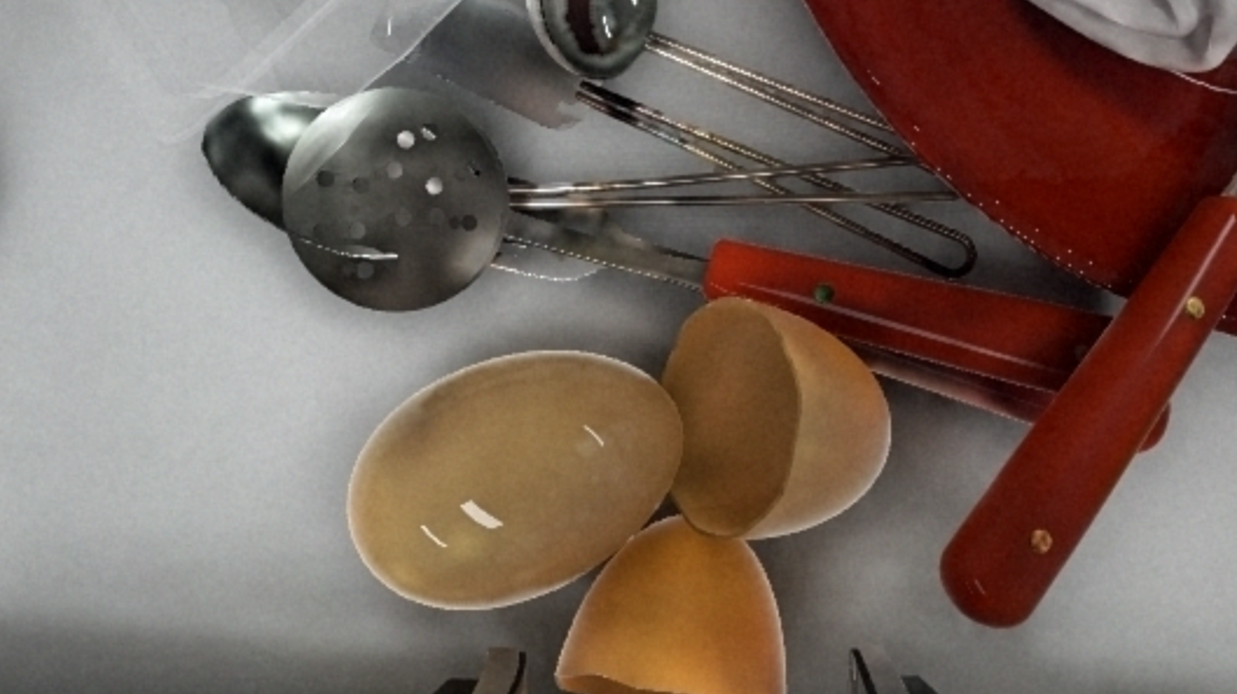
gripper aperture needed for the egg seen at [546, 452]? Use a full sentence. Measured across, the egg seen at [546, 452] comes to 4.2 centimetres.
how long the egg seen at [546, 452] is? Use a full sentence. Measured along its longest side, the egg seen at [546, 452] is about 5.9 centimetres.
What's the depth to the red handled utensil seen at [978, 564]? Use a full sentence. The depth of the red handled utensil seen at [978, 564] is 14.3 centimetres.
